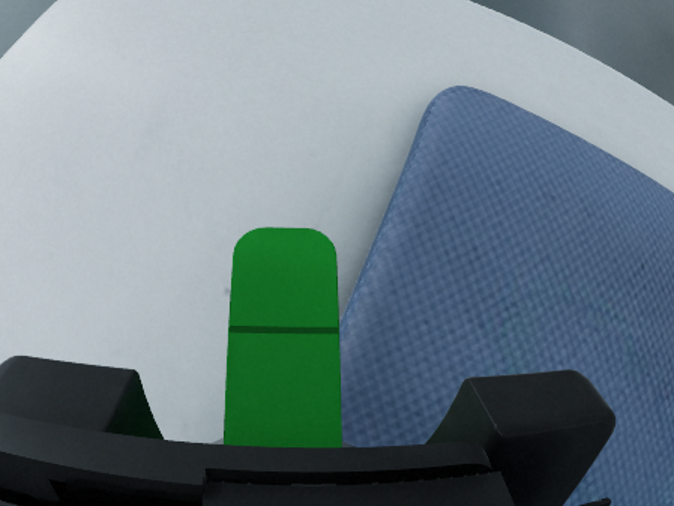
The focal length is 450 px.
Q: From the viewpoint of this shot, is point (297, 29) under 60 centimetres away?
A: yes
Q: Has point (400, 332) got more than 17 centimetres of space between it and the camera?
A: yes
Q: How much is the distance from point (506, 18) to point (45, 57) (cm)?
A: 40.5 centimetres
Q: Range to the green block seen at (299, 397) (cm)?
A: 10.9 centimetres
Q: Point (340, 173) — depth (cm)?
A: 26.9 centimetres
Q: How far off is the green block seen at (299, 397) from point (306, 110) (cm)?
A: 22.0 centimetres
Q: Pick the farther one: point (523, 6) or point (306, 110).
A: point (523, 6)
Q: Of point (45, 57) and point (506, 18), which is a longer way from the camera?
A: point (506, 18)
